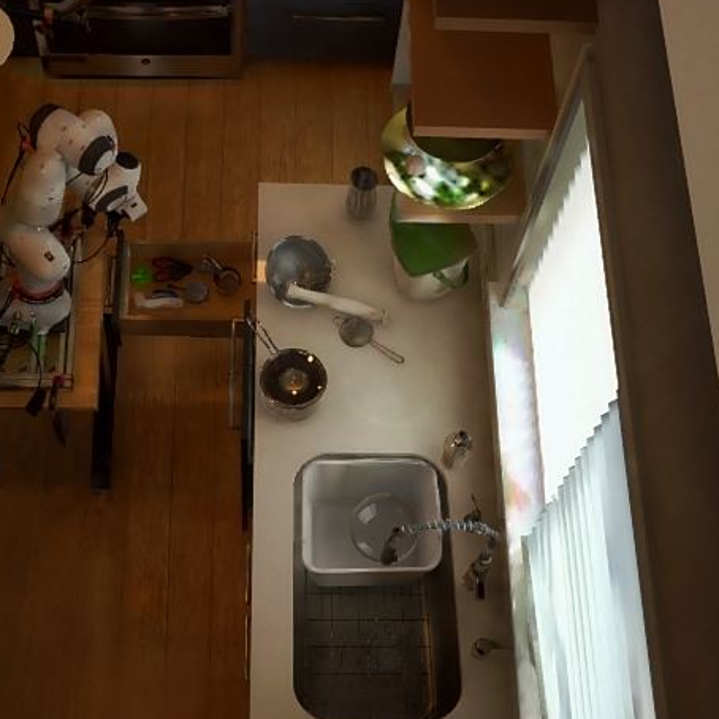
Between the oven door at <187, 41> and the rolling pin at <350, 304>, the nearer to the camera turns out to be the rolling pin.
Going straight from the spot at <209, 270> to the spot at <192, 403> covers sixty-seven centimetres.
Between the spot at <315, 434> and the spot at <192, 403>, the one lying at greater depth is the spot at <192, 403>.
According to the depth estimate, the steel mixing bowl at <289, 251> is three hundred sixty-one centimetres from the camera.
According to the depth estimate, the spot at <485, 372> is three hundred fifty-seven centimetres from the camera.
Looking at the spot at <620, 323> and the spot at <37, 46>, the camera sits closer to the spot at <620, 323>.
